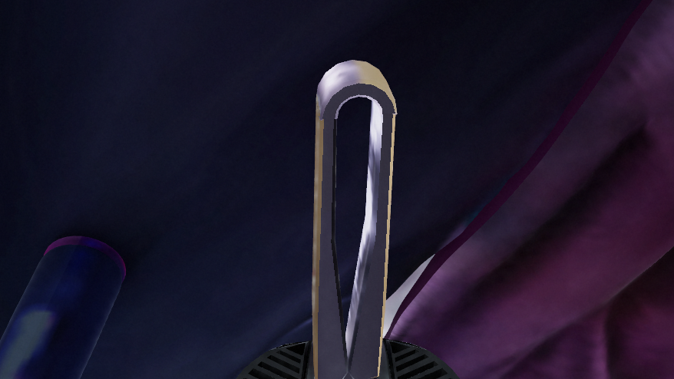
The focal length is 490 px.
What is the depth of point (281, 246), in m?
0.255
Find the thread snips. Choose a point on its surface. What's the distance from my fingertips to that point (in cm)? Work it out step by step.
Where the fingertips would meet: pixel (346, 365), depth ~ 12.5 cm
Thread snips: pixel (343, 368), depth ~ 11.6 cm
Ahead = object depth - fingertip depth = 11.6 - 12.5 = -0.9 cm
Right of the fingertips ~ -0.1 cm
Down from the fingertips ~ -0.1 cm
Total distance = sqrt(ahead**2 + right**2 + down**2) = sqrt((-0.9)**2 + (-0.1)**2 + (-0.1)**2) = 0.9 cm
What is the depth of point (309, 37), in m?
0.192
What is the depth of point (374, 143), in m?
0.078
